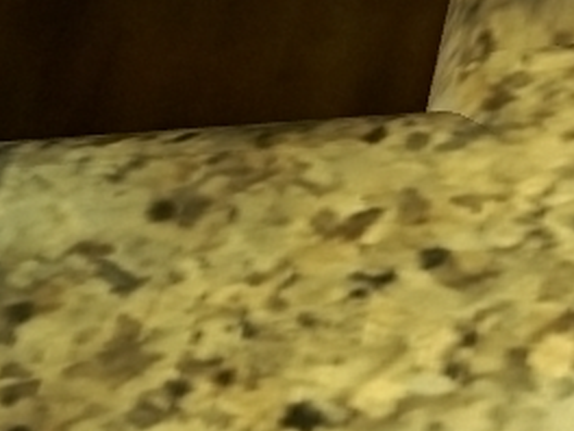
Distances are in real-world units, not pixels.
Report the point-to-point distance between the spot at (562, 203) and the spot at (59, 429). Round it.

Looks like 7 cm.

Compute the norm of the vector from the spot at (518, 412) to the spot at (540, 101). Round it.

That's roughly 6 cm.

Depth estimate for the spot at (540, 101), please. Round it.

I'd say 37 cm.

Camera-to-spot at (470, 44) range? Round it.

About 39 cm.

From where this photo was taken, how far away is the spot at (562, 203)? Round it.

35 cm, roughly.

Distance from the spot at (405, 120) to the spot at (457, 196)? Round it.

It's about 2 cm.

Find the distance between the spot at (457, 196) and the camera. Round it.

Approximately 36 cm.

